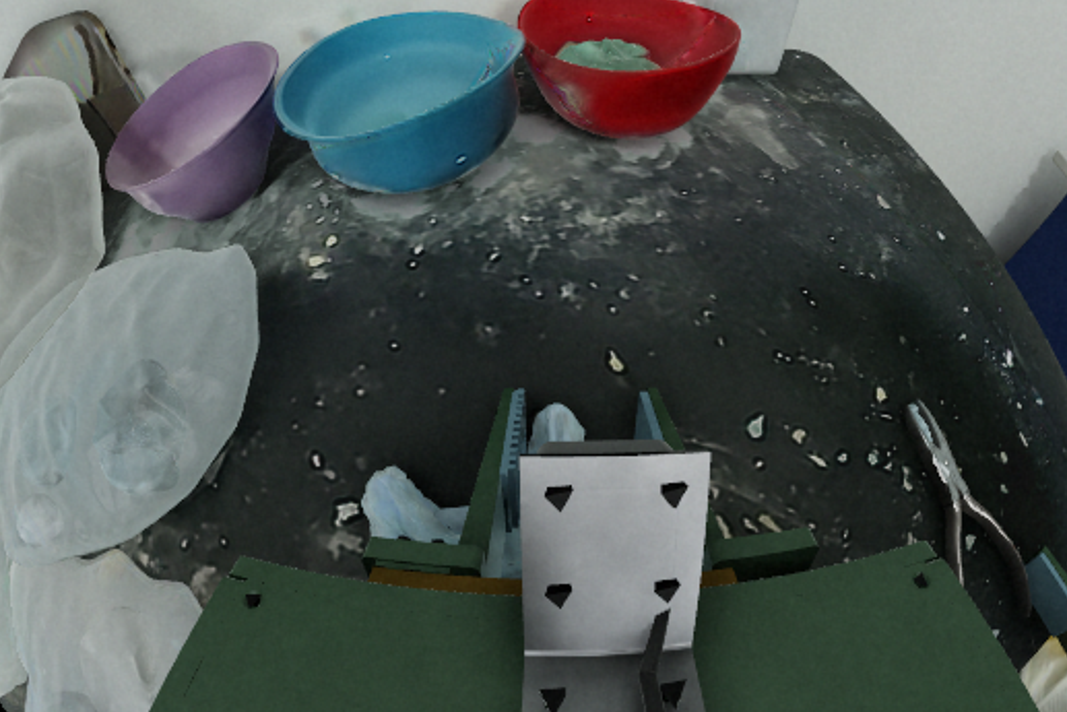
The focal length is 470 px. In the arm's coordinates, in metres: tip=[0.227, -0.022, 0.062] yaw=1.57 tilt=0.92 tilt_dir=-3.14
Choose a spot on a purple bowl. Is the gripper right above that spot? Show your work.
Purple bowl: at (211, 112)
Spot straight below the gripper: (578, 425)
Offset right in the picture ≈ -0.251 m
Offset up in the picture ≈ 0.191 m
Picture right, in the arm's axes = (cos(yaw), sin(yaw)) = (cos(1.57), sin(1.57)) = (0.001, 1.000)
Picture up, in the arm's axes = (-sin(yaw), cos(yaw)) = (-1.000, 0.001)
Move = offset right × picture right + offset up × picture up = -0.251 × (0.001, 1.000) + 0.191 × (-1.000, 0.001) = (-0.191, -0.251) m
New position = tip + move = (0.227, -0.022) + (-0.191, -0.251) = (0.036, -0.273) m
Length of the move = √((-0.191)² + (-0.251)²) = 0.315 m
Lined up (within 0.02 m)? 0.315 ≥ 0.02, so no
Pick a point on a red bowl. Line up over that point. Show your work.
Red bowl: at (583, 13)
Spot straight below the gripper: (578, 425)
Offset right in the picture ≈ 0.008 m
Offset up in the picture ≈ 0.262 m
Picture right, in the arm's axes = (cos(yaw), sin(yaw)) = (cos(1.57), sin(1.57)) = (0.001, 1.000)
Picture up, in the arm's axes = (-sin(yaw), cos(yaw)) = (-1.000, 0.001)
Move = offset right × picture right + offset up × picture up = 0.008 × (0.001, 1.000) + 0.262 × (-1.000, 0.001) = (-0.262, 0.008) m
New position = tip + move = (0.227, -0.022) + (-0.262, 0.008) = (-0.035, -0.014) m
Length of the move = √((-0.262)² + 0.008²) = 0.262 m
Lined up to begin with (within 0.02 m)? 0.262 ≥ 0.02, so no
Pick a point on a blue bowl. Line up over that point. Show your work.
Blue bowl: at (364, 85)
Spot straight below the gripper: (578, 425)
Offset right in the picture ≈ -0.129 m
Offset up in the picture ≈ 0.195 m
Picture right, in the arm's axes = (cos(yaw), sin(yaw)) = (cos(1.57), sin(1.57)) = (0.001, 1.000)
Picture up, in the arm's axes = (-sin(yaw), cos(yaw)) = (-1.000, 0.001)
Move = offset right × picture right + offset up × picture up = -0.129 × (0.001, 1.000) + 0.195 × (-1.000, 0.001) = (-0.195, -0.129) m
New position = tip + move = (0.227, -0.022) + (-0.195, -0.129) = (0.032, -0.151) m
Length of the move = √((-0.195)² + (-0.129)²) = 0.234 m
Lined up to begin with (within 0.02 m)? 0.234 ≥ 0.02, so no
